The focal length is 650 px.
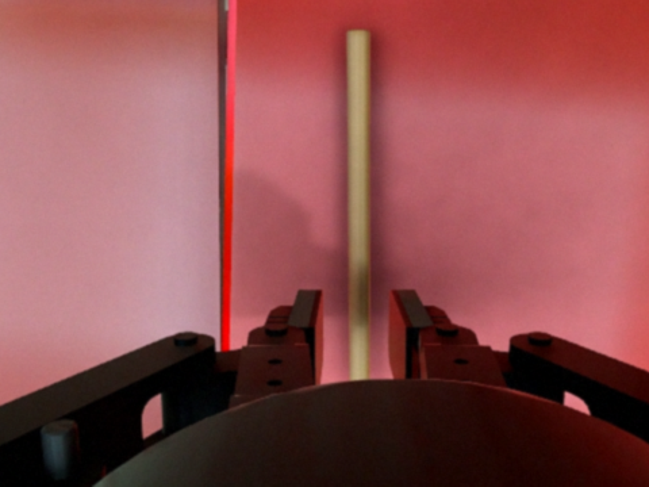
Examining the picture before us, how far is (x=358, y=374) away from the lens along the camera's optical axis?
205 mm

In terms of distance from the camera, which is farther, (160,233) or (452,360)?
(160,233)

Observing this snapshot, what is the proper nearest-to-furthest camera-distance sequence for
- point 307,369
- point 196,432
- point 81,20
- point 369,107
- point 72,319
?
point 196,432, point 307,369, point 369,107, point 81,20, point 72,319

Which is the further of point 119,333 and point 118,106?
point 119,333

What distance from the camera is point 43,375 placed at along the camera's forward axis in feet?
1.872

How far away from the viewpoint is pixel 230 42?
0.194 metres

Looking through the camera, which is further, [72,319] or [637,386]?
[72,319]

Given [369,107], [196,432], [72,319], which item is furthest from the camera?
[72,319]

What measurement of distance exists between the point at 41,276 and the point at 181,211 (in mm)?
134

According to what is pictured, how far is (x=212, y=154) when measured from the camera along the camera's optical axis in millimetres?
532

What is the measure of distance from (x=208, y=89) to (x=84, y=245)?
0.167 m

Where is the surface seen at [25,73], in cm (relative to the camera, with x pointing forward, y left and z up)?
(52.4, 23.9, 13.6)

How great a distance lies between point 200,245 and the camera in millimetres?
546

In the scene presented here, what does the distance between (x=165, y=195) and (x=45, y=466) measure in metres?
0.456

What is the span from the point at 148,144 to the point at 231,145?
0.355 meters

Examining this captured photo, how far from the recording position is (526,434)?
1.65 inches

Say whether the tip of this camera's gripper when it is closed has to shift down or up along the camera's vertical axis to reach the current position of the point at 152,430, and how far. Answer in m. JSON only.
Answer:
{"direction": "down", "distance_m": 0.142}

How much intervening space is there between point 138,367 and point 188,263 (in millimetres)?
435

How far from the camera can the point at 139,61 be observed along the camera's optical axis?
0.520 m

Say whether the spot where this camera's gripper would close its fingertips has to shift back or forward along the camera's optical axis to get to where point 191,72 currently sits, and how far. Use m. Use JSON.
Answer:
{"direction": "forward", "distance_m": 0.342}

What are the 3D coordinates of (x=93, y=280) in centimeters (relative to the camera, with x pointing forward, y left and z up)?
(55.4, 19.5, -3.2)

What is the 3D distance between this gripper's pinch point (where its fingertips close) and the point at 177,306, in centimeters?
40.2

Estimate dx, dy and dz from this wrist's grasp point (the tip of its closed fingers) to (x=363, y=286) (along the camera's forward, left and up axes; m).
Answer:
(0.021, -0.003, 0.011)

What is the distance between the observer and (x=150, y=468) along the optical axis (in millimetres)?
46

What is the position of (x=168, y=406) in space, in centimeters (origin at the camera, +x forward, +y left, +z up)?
(13.2, 3.2, -3.3)

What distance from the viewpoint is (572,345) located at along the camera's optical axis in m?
0.131

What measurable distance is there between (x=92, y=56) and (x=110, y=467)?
1.554 feet
